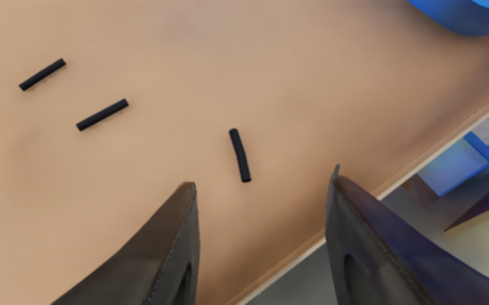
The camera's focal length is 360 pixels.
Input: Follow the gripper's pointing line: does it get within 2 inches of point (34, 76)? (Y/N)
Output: N
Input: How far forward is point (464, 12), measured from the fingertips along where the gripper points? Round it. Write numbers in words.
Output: two inches
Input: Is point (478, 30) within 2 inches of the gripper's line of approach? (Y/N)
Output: N
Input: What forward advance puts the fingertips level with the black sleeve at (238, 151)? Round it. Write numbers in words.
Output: one inch
